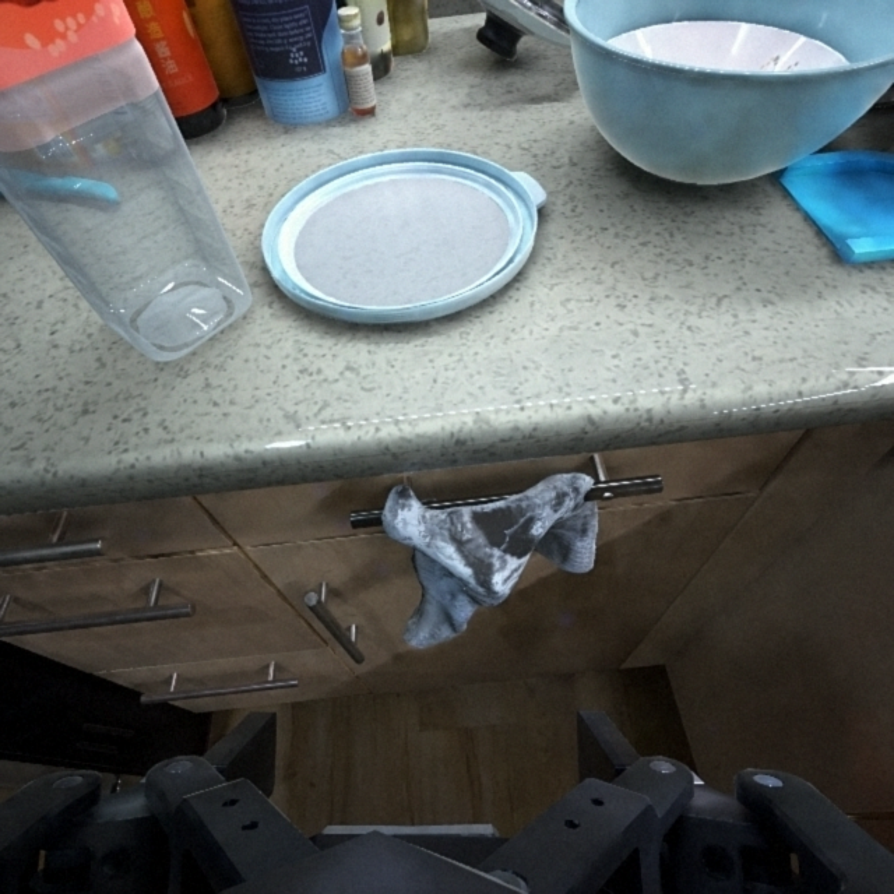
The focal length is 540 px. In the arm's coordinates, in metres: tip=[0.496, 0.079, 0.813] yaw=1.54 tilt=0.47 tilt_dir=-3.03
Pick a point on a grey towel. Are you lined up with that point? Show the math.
Grey towel: at (467, 555)
Where the gripper would land: (480, 804)
Error right in the picture ≈ 0.009 m (measured in the arm's xy plane; from this camera angle, the point appears left of the landing spot)
Error up in the picture ≈ 0.100 m
Picture right, in the arm's axes = (cos(yaw), sin(yaw)) = (cos(1.54), sin(1.54)) = (0.031, 1.000)
Picture up, in the arm's axes = (-sin(yaw), cos(yaw)) = (-1.000, 0.031)
Move = error right × picture right + error up × picture up = 0.009 × (0.031, 1.000) + 0.100 × (-1.000, 0.031) = (-0.100, 0.012) m
New position = tip + move = (0.496, 0.079) + (-0.100, 0.012) = (0.396, 0.091) m
Length of the move = √((-0.100)² + 0.012²) = 0.101 m
Lined up (within 0.02 m)? 0.101 ≥ 0.02, so no
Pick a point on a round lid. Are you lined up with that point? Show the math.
Round lid: at (454, 232)
Where the gripper would land: (480, 804)
Error right in the picture ≈ 0.006 m (measured in the arm's xy plane; from this camera angle, the point appears left of the landing spot)
Error up in the picture ≈ 0.314 m
Picture right, in the arm's axes = (cos(yaw), sin(yaw)) = (cos(1.54), sin(1.54)) = (0.031, 1.000)
Picture up, in the arm's axes = (-sin(yaw), cos(yaw)) = (-1.000, 0.031)
Move = error right × picture right + error up × picture up = 0.006 × (0.031, 1.000) + 0.314 × (-1.000, 0.031) = (-0.314, 0.016) m
New position = tip + move = (0.496, 0.079) + (-0.314, 0.016) = (0.182, 0.095) m
Length of the move = √((-0.314)² + 0.016²) = 0.314 m
Lined up (within 0.02 m)? 0.314 ≥ 0.02, so no
